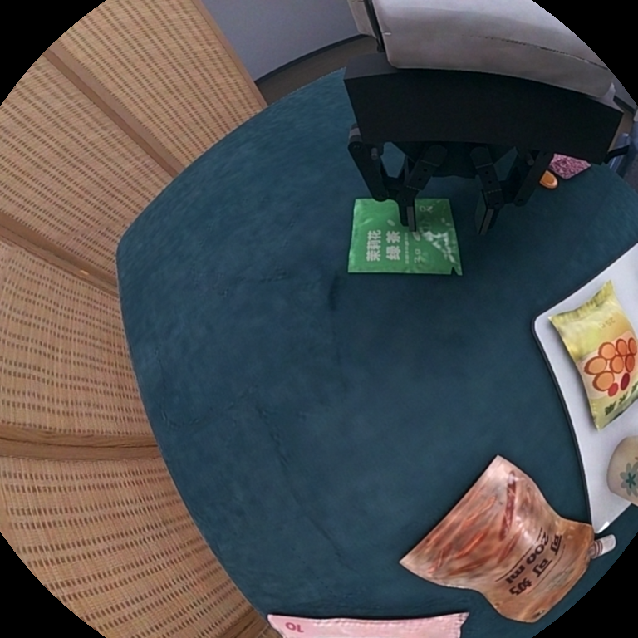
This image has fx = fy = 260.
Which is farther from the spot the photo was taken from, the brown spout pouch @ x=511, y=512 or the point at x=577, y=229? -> The point at x=577, y=229
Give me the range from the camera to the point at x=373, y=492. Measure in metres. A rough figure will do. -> 0.17 meters
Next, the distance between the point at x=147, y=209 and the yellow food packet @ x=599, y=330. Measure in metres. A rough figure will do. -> 0.68 meters
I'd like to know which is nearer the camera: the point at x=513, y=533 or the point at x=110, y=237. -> The point at x=513, y=533
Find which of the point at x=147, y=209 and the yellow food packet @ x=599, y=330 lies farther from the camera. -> The point at x=147, y=209
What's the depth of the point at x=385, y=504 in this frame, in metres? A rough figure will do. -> 0.16 meters
